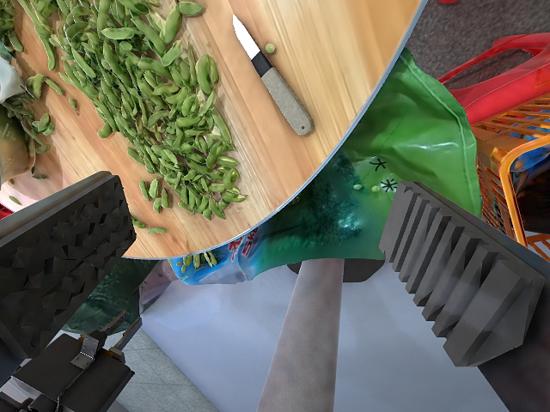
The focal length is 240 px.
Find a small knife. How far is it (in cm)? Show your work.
Pixel: (288, 107)
Endpoints: (232, 20), (307, 132)
Apparent span = sqrt((307 - 232)^2 + (132 - 20)^2) = 135 px
Real span ≈ 14.7 cm
Distance from the camera = focal length * real span / apparent span = 240 * 14.7 / 135 = 26.1 cm
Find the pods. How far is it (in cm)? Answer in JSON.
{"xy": [15, 108], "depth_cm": 39.8}
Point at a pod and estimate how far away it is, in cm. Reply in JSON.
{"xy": [32, 81], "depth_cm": 37.1}
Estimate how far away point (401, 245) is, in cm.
6.6
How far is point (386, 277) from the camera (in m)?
1.21
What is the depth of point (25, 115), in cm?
42.0
